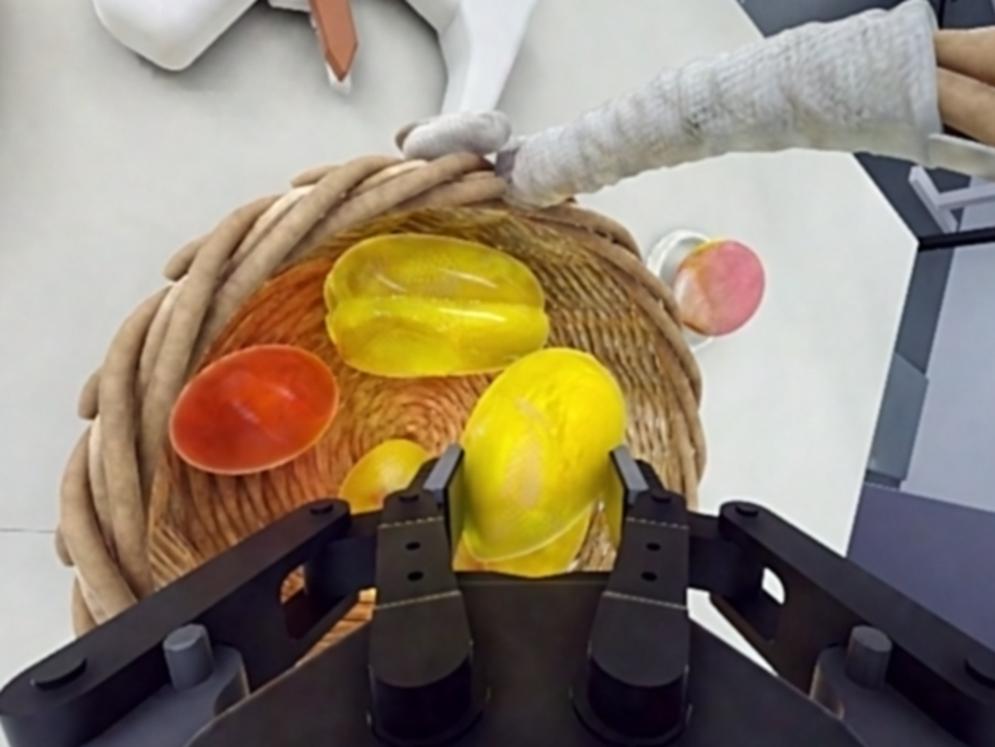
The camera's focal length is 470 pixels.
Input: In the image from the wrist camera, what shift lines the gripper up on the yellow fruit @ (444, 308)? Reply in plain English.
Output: For the TCP to aim directly at the yellow fruit @ (444, 308), the required in-plane correction is 3.3cm to the left and 5.2cm up.
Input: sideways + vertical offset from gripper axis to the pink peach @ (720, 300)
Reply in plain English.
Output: To center the pink peach @ (720, 300) on the tool axis, the gripper moves 10.8cm to the right and 4.9cm up.
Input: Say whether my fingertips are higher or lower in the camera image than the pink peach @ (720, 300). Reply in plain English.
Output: The fingertips are lower in the camera image.
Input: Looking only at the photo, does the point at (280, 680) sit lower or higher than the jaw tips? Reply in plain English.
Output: In the photo, the point at (280, 680) appears lower than the jaw tips.
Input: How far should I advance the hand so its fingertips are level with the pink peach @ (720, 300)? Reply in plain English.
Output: The approach depth from the fingertips to the pink peach @ (720, 300) is about 14.7cm.
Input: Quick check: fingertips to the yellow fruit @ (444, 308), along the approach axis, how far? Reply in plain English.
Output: The forward offset of the yellow fruit @ (444, 308) from the gripper's fingertips along the gripper's pointing direction is 3.2cm.
